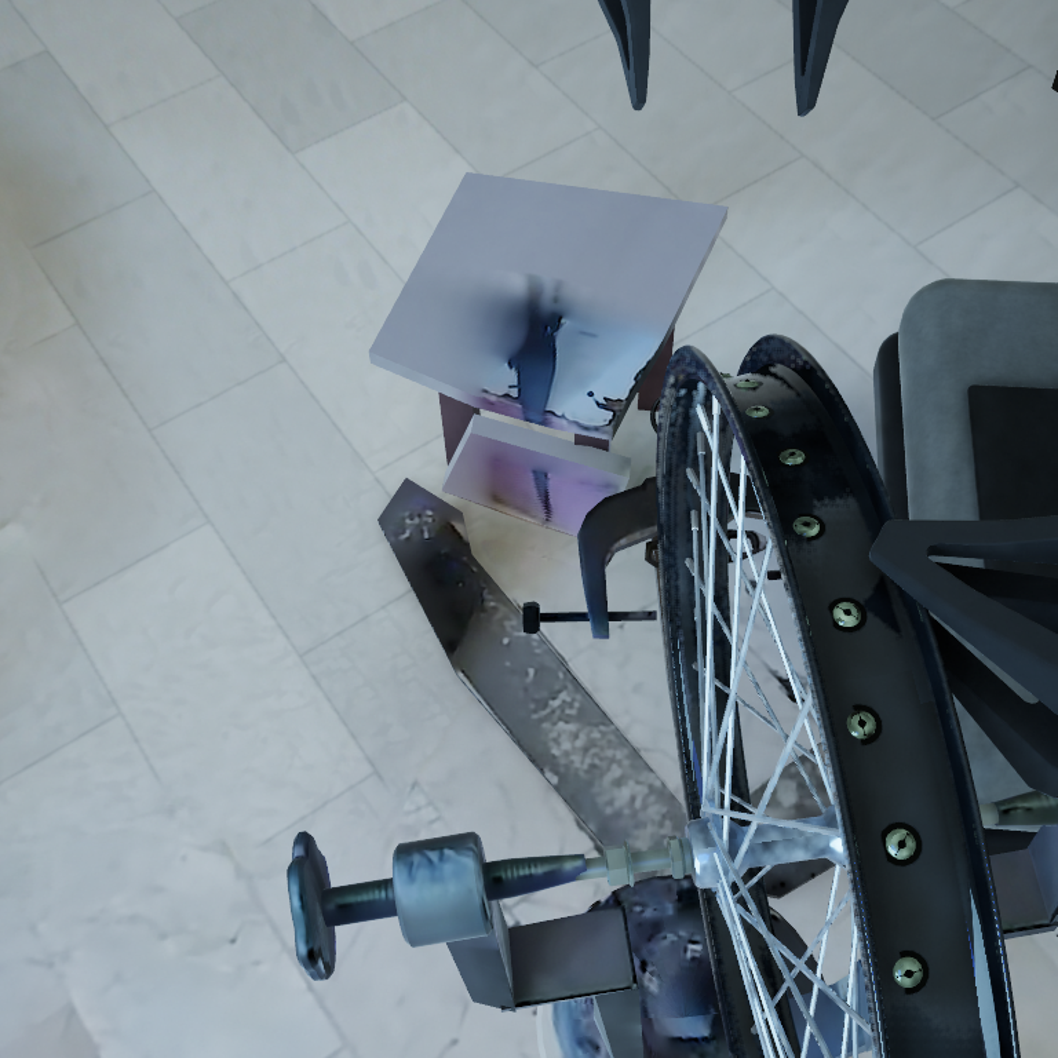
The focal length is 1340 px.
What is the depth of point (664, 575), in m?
0.732
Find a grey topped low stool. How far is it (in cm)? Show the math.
Position in the image: (543, 256)
Opposite edges: (467, 499), (584, 187)
Span in the image = √((584 − 467)² + (499 − 187)²) = 333 px
True span ≈ 28.4 cm
Distance from the camera = focal length × true span ÷ span in the image = 1340 × 28.4 ÷ 333 = 114.3 cm
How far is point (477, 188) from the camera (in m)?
1.150
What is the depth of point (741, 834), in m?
0.558
